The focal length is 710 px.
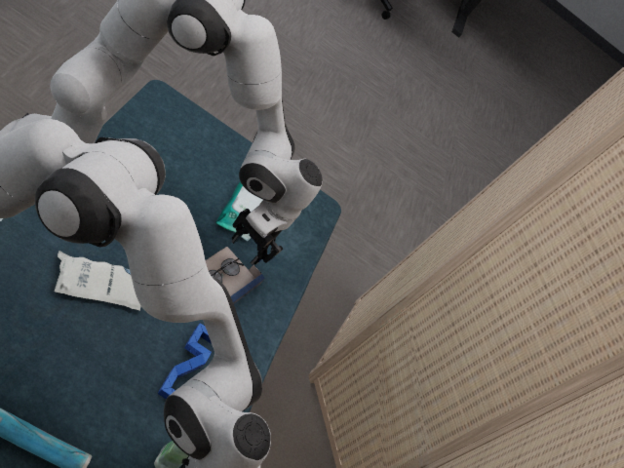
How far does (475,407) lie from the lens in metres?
2.025

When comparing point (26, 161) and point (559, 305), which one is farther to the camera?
point (559, 305)

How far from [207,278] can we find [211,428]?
23.8 centimetres

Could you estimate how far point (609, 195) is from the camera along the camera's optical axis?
1.725 meters

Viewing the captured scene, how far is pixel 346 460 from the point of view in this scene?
8.230 ft

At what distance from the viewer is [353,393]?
2507 millimetres

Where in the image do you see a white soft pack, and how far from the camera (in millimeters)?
(72,269), 1584 millimeters

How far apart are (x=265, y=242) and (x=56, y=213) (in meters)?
0.738

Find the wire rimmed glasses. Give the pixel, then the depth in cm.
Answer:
(233,269), 185.8 cm

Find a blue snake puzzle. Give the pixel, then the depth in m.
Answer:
[199, 358], 1.583 m

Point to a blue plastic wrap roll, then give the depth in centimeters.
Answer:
(10, 426), 131.8 centimeters

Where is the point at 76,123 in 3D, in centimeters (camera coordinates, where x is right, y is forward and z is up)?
(-52.3, 157.3, 24.6)

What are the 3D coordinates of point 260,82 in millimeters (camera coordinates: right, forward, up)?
(-100, 1390, 298)

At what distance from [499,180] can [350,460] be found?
110.6cm

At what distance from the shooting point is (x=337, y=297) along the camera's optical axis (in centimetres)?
306.0

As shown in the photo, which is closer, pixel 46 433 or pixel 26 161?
pixel 26 161

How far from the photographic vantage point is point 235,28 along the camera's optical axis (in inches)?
52.48

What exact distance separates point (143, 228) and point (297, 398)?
1.802 metres

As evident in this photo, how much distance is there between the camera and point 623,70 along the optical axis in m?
2.095

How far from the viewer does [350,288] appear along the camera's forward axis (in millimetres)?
3134

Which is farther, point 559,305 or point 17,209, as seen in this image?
point 559,305
